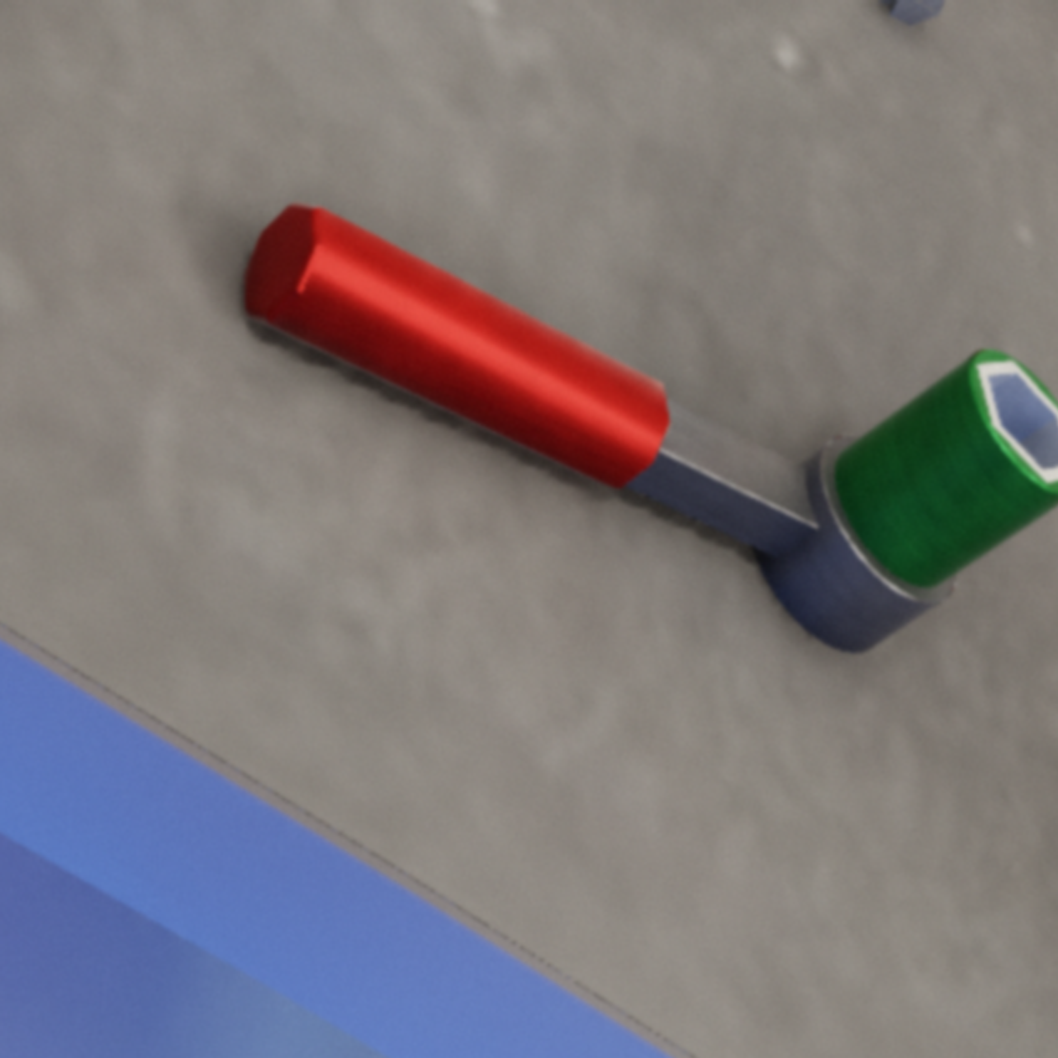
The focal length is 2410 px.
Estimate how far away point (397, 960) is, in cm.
25.0
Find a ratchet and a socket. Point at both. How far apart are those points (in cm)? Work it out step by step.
Ratchet: at (509, 370), depth ≈ 27.9 cm
Socket: at (982, 476), depth ≈ 30.0 cm
Gap in the image plane ≈ 5.9 cm
Depth gap = 30.0 - 27.9 = 2.1 cm
Total distance = sqrt(gap in the image plane^2 + depth gap^2) = sqrt(5.9^2 + 2.1^2) = 6.3 cm
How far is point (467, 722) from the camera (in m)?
0.261
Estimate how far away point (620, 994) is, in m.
0.256
